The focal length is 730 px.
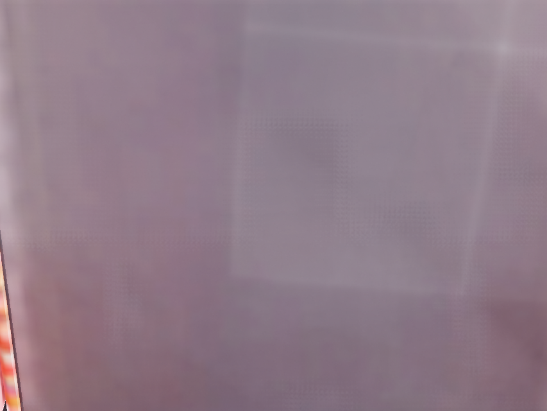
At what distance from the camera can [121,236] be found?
0.290 ft

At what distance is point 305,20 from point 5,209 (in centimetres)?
4.2

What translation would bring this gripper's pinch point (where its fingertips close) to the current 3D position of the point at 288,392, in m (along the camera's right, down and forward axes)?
(-0.001, 0.017, -0.005)

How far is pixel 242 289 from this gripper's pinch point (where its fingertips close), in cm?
1.3

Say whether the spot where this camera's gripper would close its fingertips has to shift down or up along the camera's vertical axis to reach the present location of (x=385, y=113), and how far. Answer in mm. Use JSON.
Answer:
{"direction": "up", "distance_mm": 17}

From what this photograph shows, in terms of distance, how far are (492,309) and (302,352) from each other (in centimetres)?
2.4

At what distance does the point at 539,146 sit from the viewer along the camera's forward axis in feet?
0.274

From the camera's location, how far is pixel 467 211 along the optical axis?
3.40 inches

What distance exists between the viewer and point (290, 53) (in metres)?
0.081

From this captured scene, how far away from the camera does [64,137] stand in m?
0.084

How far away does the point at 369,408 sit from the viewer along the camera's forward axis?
0.095 metres

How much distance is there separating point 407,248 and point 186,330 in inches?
1.16

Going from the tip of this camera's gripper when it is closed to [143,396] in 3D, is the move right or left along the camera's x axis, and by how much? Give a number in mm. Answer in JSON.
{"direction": "left", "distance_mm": 20}

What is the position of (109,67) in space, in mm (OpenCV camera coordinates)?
(-18, -15, 82)

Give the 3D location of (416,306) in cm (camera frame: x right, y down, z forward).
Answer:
(1.8, 1.3, 9.1)

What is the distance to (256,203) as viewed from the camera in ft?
0.284

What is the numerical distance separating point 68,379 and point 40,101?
0.036 metres

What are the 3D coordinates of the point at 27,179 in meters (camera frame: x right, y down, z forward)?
(-0.029, -0.003, 0.086)

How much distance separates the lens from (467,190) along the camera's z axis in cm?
8.6

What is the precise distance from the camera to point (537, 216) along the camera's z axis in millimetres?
86
